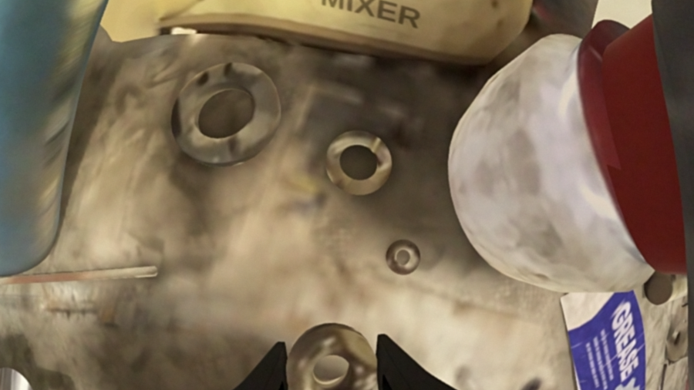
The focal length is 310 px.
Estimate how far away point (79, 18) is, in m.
0.080
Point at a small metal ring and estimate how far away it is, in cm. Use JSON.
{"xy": [306, 380], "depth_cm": 10.5}
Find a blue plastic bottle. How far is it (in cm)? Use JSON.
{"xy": [44, 52], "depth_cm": 7.5}
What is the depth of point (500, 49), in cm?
13.8
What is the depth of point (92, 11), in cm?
8.6
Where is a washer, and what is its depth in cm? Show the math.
Pixel: (379, 176)
Endpoints: (325, 162), (391, 162)
Span in pixels = 391 - 325 = 66 px
True span ≈ 3.4 cm
Depth = focal length × true span / span in pixels = 310 × 3.4 / 66 = 16.0 cm
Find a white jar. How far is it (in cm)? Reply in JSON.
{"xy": [564, 206], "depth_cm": 7.9}
